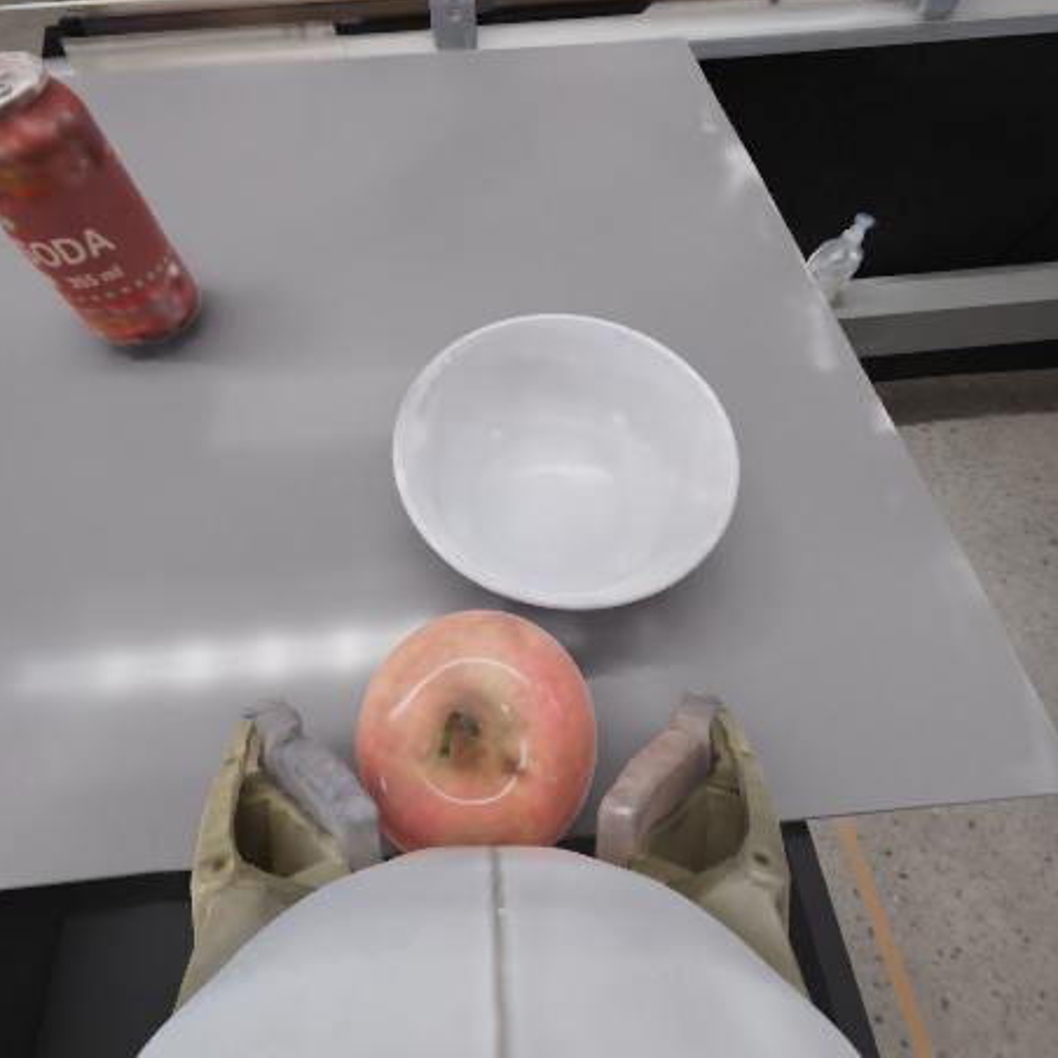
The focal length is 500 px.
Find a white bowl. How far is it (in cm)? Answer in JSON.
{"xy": [525, 450], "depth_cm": 25.2}
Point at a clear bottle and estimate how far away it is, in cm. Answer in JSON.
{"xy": [839, 251], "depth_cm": 86.0}
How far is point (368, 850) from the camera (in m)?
0.102
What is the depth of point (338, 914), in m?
0.062
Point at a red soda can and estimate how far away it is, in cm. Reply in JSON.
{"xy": [17, 113], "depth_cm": 20.0}
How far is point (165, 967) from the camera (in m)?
0.353
